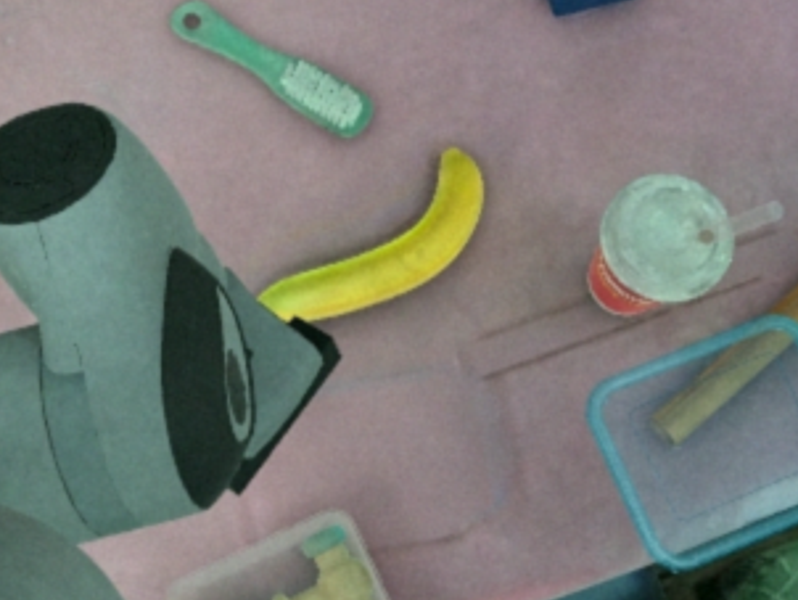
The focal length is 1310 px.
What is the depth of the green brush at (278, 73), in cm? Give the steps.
True size ~ 17.2 cm
Opposite edges: (171, 13), (366, 122)
Size in the image = sqrt((366 - 171)**2 + (122 - 13)**2) = 223 px
Distance from the camera = focal length * true size / size in the image = 1310 * 17.2 / 223 = 101.0 cm
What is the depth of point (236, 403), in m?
0.549
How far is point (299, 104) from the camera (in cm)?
97.5
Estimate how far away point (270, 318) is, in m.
0.643
